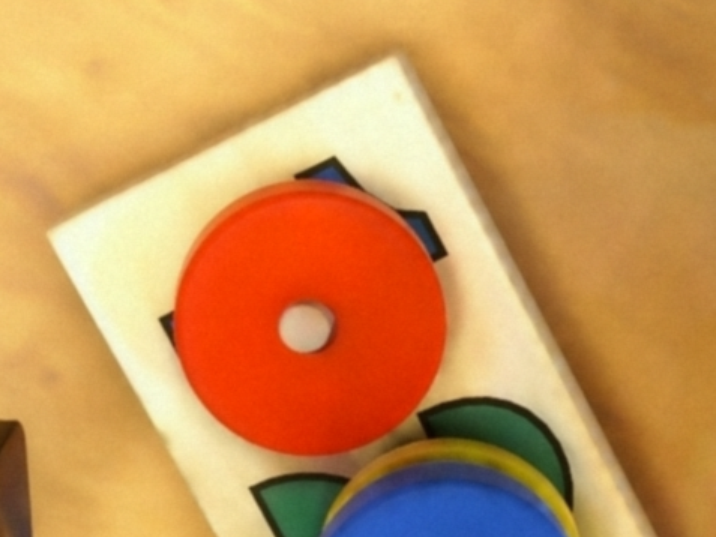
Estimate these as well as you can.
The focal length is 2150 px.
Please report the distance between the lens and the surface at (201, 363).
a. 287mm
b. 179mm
a.
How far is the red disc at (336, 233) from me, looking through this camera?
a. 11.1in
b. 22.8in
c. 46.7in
a.
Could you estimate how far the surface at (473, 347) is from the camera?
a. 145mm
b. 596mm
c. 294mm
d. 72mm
c.
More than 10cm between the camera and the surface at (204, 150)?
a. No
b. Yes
b.
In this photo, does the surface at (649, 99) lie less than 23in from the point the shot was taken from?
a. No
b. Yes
b.
